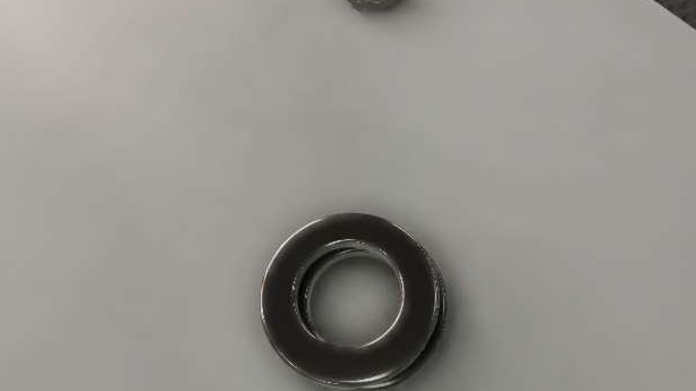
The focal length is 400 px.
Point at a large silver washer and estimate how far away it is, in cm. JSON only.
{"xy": [357, 370], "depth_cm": 7.1}
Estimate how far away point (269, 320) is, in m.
0.076
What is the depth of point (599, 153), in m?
0.093
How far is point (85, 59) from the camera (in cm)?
11.8
